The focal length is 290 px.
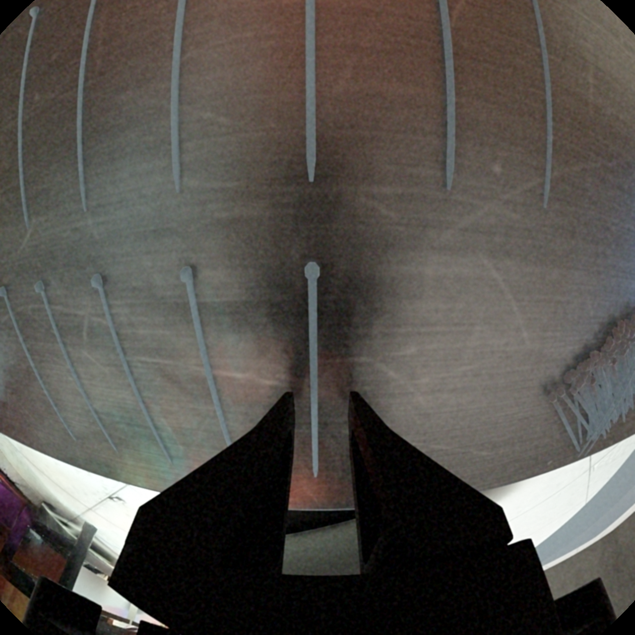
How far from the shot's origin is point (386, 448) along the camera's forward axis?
0.209ft

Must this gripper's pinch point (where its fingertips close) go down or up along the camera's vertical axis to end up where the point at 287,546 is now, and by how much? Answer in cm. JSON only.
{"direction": "down", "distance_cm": 19.0}

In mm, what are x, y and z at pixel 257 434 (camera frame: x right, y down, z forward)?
(-16, 31, 72)

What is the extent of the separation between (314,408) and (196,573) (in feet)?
0.294

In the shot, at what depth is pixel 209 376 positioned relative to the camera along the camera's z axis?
11.0cm

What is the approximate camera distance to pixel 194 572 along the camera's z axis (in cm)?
2.9

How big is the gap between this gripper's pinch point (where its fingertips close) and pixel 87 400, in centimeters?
12.9

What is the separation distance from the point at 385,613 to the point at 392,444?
4.3cm

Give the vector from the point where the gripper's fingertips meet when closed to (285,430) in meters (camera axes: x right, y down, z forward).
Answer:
(-0.011, 0.002, -0.025)

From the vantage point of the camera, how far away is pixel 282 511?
0.080m

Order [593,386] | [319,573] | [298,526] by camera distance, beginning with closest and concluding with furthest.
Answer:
[593,386], [319,573], [298,526]

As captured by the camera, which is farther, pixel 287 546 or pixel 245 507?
pixel 287 546

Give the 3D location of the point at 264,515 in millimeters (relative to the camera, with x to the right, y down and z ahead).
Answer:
(-17, 64, 79)

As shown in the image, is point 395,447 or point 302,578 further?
point 395,447

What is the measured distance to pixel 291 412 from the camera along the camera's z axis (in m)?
0.100

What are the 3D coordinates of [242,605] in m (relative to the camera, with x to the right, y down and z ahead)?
(-0.010, 0.040, 0.026)

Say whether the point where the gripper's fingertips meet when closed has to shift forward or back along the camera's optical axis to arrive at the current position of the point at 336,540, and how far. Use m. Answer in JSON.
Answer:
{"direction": "forward", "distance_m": 0.095}

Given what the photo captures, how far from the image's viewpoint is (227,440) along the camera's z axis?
12.8cm

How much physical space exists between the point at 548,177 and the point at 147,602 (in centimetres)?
15.0

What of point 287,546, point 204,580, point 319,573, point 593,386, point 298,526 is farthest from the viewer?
point 298,526

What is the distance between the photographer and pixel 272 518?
0.079 m

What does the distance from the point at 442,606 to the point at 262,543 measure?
43 millimetres

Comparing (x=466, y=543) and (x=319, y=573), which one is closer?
(x=466, y=543)

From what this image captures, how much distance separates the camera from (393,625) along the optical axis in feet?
0.075

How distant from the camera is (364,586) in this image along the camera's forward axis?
0.028m

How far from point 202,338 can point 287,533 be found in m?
0.271
